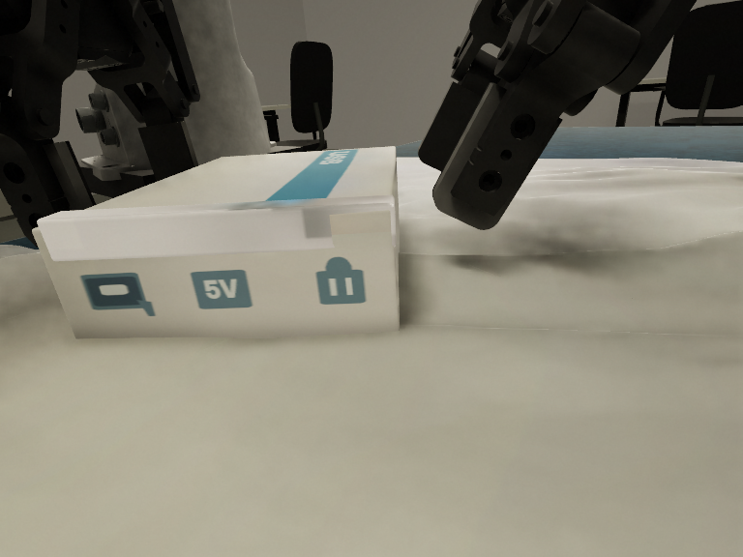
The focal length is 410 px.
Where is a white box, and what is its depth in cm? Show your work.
Pixel: (205, 232)
Edge pixels: (43, 260), (399, 238)
Size in the image = sqrt((399 - 43)^2 + (260 - 238)^2) = 357 px
Physical size: about 9.6 cm
Depth = focal length * physical size / size in the image = 410 * 9.6 / 357 = 11.0 cm
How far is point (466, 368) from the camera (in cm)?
10.0
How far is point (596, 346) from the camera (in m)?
0.103
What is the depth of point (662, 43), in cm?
8.5
